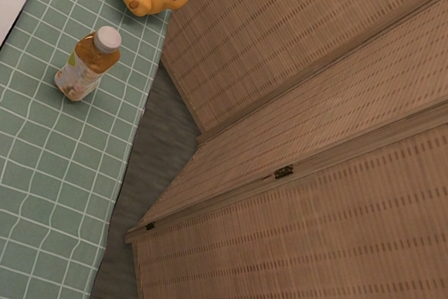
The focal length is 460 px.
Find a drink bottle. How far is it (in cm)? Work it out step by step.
Location: (82, 58)
Endpoints: (70, 54), (99, 79)
Size in pixels = sqrt((99 - 70)**2 + (79 - 54)**2) = 38 px
Physical size ~ 5.8 cm
Distance from the camera = focal length * physical size / size in pixels = 460 * 5.8 / 38 = 70.2 cm
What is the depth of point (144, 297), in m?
1.44
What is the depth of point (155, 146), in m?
1.75
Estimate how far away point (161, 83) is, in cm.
186.2
